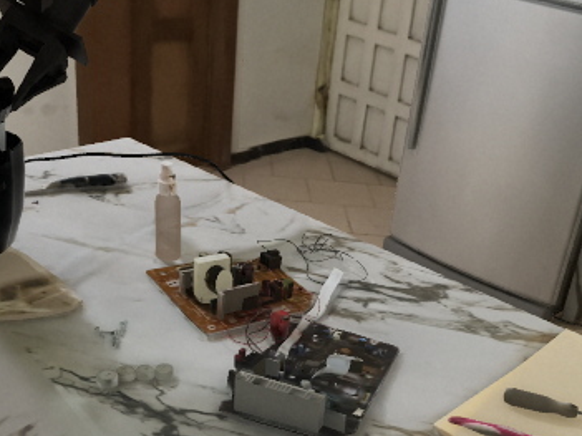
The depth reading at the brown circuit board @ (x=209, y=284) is 92.9 cm.
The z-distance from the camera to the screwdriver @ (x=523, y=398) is 78.6 cm.
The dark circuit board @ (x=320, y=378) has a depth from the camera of 81.4 cm.
